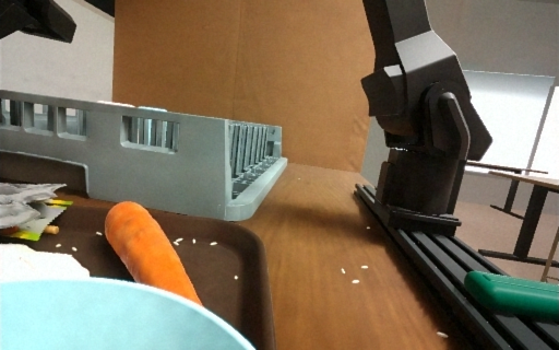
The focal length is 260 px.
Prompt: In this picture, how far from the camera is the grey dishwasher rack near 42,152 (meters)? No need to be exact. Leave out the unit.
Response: 0.28

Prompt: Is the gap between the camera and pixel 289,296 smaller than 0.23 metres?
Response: Yes

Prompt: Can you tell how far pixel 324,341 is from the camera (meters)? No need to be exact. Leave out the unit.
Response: 0.13

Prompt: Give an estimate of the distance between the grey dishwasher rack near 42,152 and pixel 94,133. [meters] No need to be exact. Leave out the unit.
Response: 0.07

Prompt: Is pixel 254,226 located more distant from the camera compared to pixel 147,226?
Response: Yes

